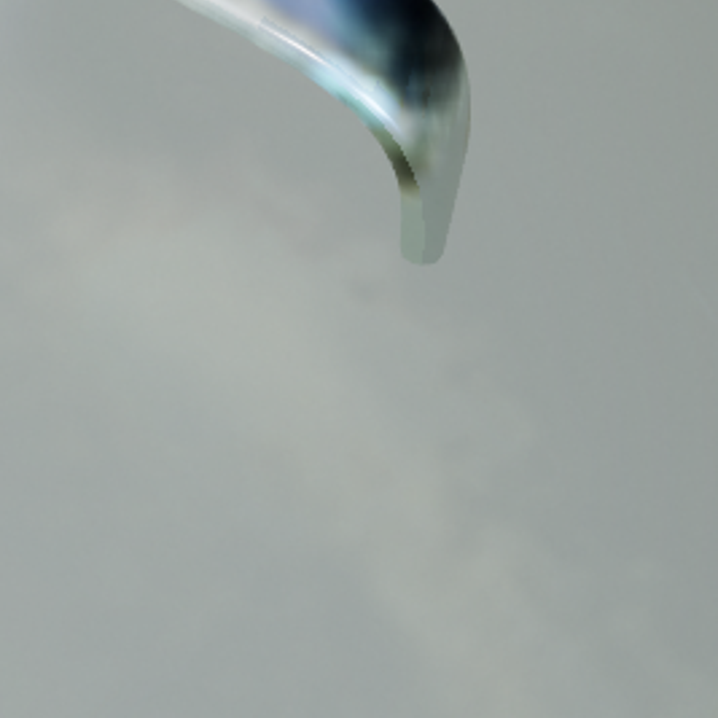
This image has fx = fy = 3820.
How far back from the lens is the spot at pixel 412,240? A rough figure will do.
I'd say 0.35 m.

What is the distance between the camera and the spot at pixel 412,47? A rough figure will do.
The camera is 0.34 m from the spot at pixel 412,47.

Estimate depth: the spot at pixel 275,52. A rough figure will do.
Around 0.33 m.

Tell me the distance from the camera to the spot at pixel 407,259. A rough figure will do.
It's 0.35 m away.

Quick check: how far is the spot at pixel 412,47 from the spot at pixel 412,240? A rough figure will do.
About 0.02 m.

